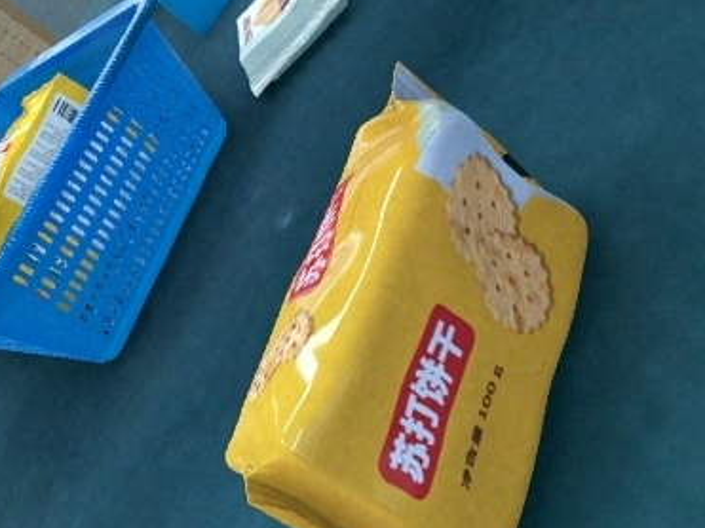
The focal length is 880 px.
[request] I want to know how far the white snack packet at <278, 10> is from the camera. [cm] Answer in a sentence.
[reply] The depth of the white snack packet at <278, 10> is 59.3 centimetres.
[request] what's the gap in depth from the spot at pixel <377, 416> to the spot at pixel <590, 132>
[cm] Answer in a sentence.
[reply] The difference in camera distance, the spot at pixel <590, 132> minus the spot at pixel <377, 416>, is 10.5 centimetres.
[request] Who's farther from the camera here, the spot at pixel <479, 99> or the yellow biscuit pack at <356, 405>? Answer in a sentence.
[reply] As for the spot at pixel <479, 99> and the yellow biscuit pack at <356, 405>, the farther away is the spot at pixel <479, 99>.
[request] Where along the depth axis is the spot at pixel <504, 454>, counting from the camera (cm)? Answer in a sentence.
[reply] From the viewpoint of this photo, the spot at pixel <504, 454> is 27.5 centimetres away.
[request] i need the depth for the spot at pixel <375, 295>
[cm] Answer in a sentence.
[reply] Relative to the camera, the spot at pixel <375, 295> sits at a depth of 25.0 centimetres.
[request] What is the Euclidean distance between the white snack packet at <278, 10> and the yellow biscuit pack at <356, 405> (cm)? Answer in a sentence.
[reply] As the crow flies, the white snack packet at <278, 10> to the yellow biscuit pack at <356, 405> is 41.2 centimetres.
[request] Please report the distance between the lens and the spot at pixel <409, 122>. [cm] Answer in a sentence.
[reply] Judging by eye, the spot at pixel <409, 122> is 28.7 centimetres from the camera.
[request] What's the depth to the spot at pixel <578, 342> (cm)? Answer in a sentence.
[reply] The camera sees the spot at pixel <578, 342> at a depth of 30.3 centimetres.
